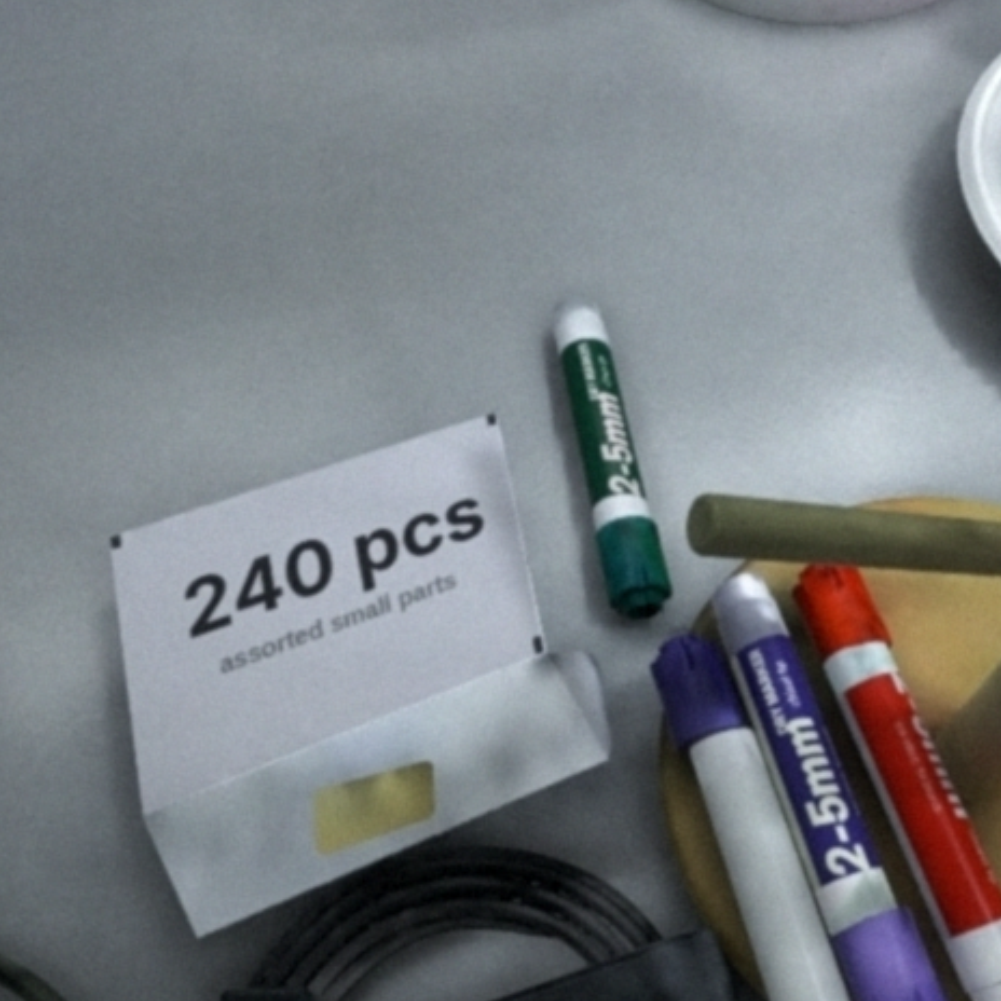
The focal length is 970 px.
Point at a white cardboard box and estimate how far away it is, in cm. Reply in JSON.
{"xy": [389, 607], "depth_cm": 26.1}
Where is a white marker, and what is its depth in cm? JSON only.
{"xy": [762, 848], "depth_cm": 23.8}
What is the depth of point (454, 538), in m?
0.271
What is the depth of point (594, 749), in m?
0.250
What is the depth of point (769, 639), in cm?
26.3
